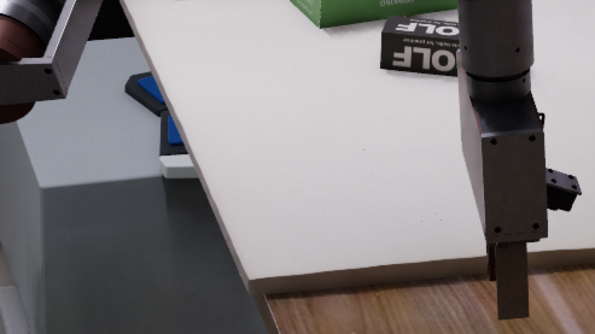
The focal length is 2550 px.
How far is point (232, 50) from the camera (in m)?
2.365
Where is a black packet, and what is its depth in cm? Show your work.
Position in the image: (397, 47)
Opposite edges: (417, 72), (422, 19)
Span in pixels = √((422 − 417)² + (72 − 19)²) = 53 px
Actual span ≈ 5.1 cm
Distance from the camera = focal length × actual span ÷ span in pixels = 2550 × 5.1 ÷ 53 = 245.4 cm
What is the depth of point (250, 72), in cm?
232.0
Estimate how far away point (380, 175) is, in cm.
213.8
